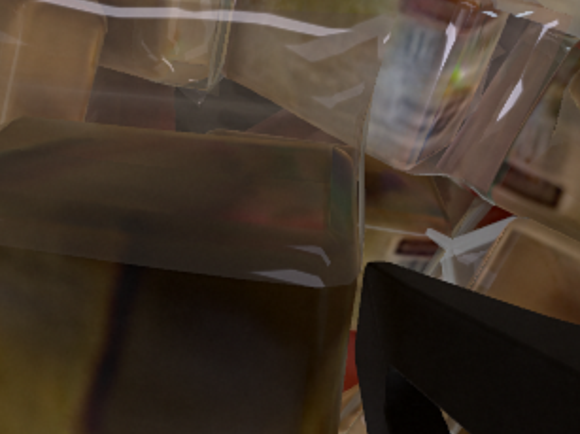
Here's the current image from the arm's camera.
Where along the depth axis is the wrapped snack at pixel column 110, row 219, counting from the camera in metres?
0.073 m
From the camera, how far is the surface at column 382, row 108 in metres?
0.208 m
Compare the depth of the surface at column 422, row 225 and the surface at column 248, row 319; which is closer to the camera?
the surface at column 248, row 319
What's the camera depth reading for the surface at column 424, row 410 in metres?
0.091 m
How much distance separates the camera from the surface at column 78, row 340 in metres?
0.077 m
